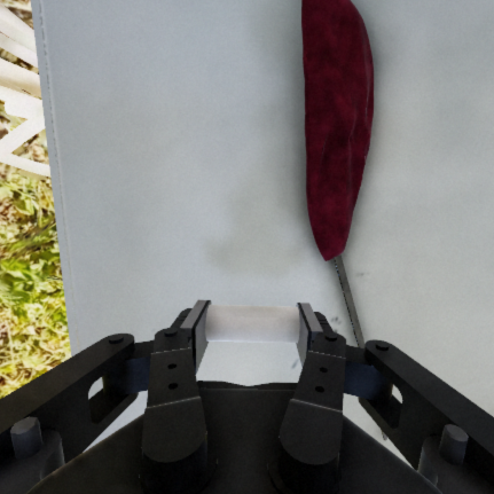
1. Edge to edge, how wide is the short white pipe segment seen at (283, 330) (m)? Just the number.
0.018
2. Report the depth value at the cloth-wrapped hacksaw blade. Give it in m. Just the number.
0.156
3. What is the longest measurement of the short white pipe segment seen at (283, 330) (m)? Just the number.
0.047
